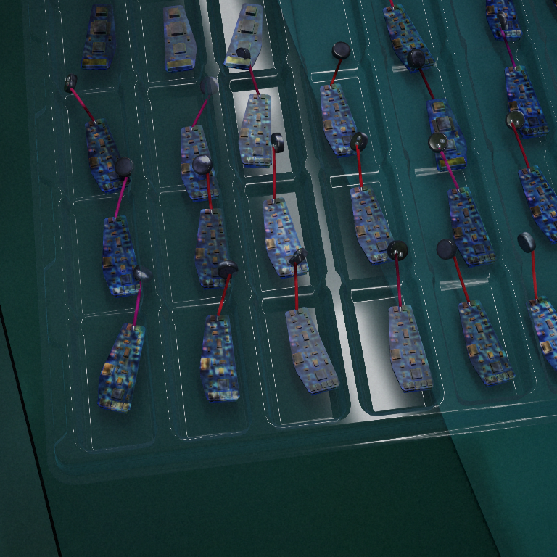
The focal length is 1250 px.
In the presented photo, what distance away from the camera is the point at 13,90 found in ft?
1.436

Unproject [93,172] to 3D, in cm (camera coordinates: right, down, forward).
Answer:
(-6.1, -3.5, 41.4)

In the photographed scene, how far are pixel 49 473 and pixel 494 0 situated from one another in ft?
0.747

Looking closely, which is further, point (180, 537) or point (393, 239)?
point (393, 239)

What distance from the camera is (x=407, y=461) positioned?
0.376 meters

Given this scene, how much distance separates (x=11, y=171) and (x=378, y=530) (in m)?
0.172

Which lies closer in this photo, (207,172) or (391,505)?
(391,505)

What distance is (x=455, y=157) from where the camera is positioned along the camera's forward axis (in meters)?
0.419

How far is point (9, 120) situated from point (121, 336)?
3.79 inches

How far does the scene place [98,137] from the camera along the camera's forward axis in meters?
0.421

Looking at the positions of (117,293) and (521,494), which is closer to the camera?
(521,494)

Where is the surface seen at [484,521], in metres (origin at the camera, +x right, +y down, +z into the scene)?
(0.061, 0.072, 0.368)

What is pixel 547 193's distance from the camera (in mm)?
411

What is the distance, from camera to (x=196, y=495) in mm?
371

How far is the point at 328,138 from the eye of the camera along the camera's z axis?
42.1cm

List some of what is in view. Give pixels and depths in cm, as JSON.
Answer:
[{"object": "small blue circuit board", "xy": [178, 59], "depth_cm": 43.7}]

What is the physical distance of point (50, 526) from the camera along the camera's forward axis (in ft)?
1.206

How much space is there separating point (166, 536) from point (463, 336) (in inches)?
4.32
